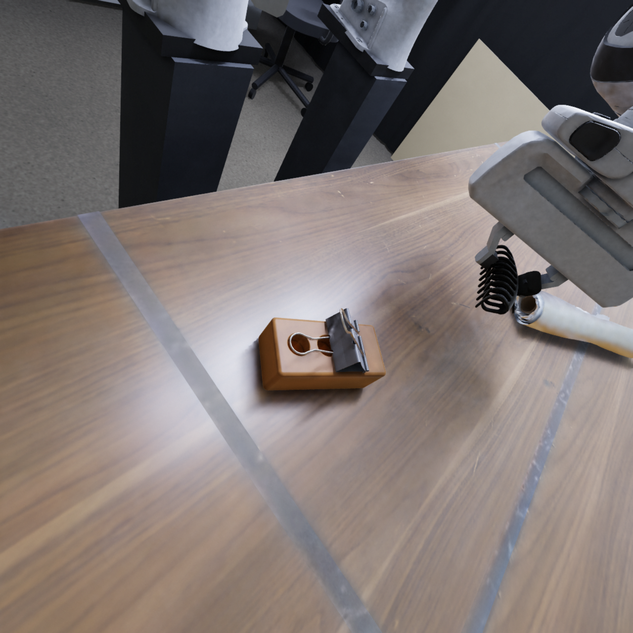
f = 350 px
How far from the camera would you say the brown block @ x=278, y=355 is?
Approximately 28.2cm
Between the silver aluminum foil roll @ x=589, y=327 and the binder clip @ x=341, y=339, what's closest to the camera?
The binder clip
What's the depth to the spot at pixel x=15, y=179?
Approximately 120.5cm
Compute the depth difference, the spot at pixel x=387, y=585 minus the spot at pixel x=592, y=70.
Approximately -5.9cm
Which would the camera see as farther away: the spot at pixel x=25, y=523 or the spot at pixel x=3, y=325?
The spot at pixel x=3, y=325
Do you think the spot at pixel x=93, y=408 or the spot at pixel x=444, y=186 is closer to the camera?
The spot at pixel x=93, y=408
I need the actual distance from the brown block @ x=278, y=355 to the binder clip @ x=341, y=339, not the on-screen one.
Approximately 5.7cm
